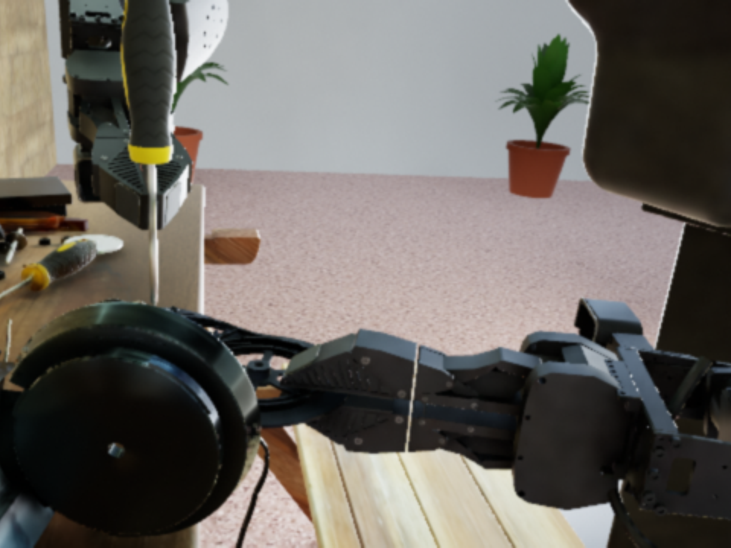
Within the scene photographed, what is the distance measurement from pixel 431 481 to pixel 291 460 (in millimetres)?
454

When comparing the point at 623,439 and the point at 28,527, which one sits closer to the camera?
the point at 28,527

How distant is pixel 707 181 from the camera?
55.9 cm

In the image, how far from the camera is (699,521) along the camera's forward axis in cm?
80.2

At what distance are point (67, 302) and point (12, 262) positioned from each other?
137 millimetres

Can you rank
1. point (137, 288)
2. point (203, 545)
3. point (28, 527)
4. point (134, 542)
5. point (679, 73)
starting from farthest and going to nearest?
point (203, 545)
point (137, 288)
point (679, 73)
point (134, 542)
point (28, 527)

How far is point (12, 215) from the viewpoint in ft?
2.824

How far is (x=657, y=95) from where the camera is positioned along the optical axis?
58.2cm

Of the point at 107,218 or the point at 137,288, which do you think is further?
the point at 107,218

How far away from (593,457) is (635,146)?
1.092 feet

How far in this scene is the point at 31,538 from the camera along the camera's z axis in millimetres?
334

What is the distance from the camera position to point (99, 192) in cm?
45.9

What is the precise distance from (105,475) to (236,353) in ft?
0.402

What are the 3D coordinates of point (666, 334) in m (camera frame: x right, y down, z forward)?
(0.340, 0.068, 0.808)

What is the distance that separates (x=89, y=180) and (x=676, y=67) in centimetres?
51.5

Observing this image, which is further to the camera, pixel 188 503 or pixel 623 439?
pixel 623 439

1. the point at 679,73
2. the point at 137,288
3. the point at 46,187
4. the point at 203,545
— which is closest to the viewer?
the point at 679,73

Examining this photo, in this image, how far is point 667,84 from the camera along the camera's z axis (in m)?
0.572

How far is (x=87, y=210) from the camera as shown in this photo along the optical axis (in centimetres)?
95.3

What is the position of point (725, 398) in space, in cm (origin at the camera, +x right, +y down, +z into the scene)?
(18.7, 6.5, 37.3)

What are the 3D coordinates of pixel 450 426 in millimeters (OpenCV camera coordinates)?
(47, 85, 390)

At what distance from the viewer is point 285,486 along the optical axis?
4.583 ft

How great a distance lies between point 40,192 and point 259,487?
1.648 ft
